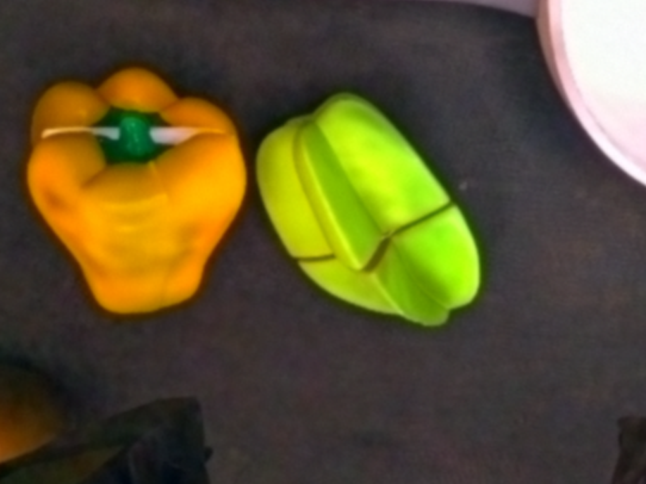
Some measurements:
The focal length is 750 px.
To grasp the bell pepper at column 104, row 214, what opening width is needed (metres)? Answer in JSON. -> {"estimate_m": 0.044}
